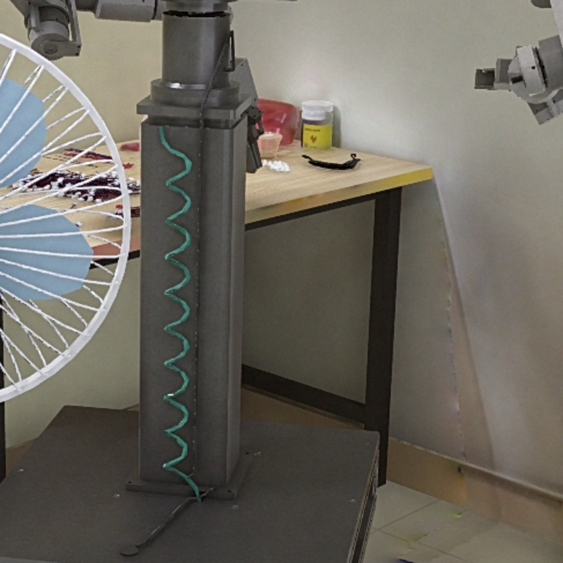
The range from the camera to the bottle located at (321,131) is 3.50 m.
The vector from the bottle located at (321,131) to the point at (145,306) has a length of 1.19 m.
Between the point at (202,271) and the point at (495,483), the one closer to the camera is the point at (202,271).
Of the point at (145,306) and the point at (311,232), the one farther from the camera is the point at (311,232).
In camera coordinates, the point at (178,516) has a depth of 2.39 m.
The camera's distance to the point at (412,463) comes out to 3.56 m.
